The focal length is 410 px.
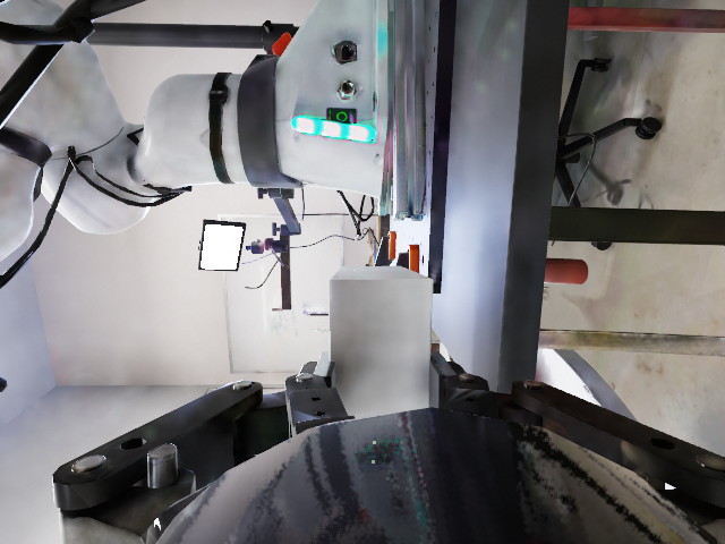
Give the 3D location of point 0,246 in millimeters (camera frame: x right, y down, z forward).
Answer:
(-308, -22, 353)

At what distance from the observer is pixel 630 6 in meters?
1.440

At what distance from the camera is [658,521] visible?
0.030 meters

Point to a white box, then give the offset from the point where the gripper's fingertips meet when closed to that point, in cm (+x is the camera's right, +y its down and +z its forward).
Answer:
(378, 291), offset (-0.1, -3.6, -2.3)

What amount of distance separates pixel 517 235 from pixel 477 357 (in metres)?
0.080

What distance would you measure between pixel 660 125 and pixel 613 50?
1.433 ft

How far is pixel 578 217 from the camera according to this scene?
45.1 centimetres

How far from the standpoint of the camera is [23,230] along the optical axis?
36.9 centimetres

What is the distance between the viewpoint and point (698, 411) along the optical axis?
3.800 feet

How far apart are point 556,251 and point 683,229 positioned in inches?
62.71

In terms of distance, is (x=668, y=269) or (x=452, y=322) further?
(x=668, y=269)

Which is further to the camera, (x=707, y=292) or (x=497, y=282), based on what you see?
(x=707, y=292)

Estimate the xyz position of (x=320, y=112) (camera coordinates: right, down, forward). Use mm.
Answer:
(-39, -147, 382)

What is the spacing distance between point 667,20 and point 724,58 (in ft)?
0.805

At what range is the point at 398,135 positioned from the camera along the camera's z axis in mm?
351

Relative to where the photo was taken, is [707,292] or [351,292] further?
[707,292]

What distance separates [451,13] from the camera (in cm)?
30.6

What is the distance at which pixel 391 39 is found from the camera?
470 mm
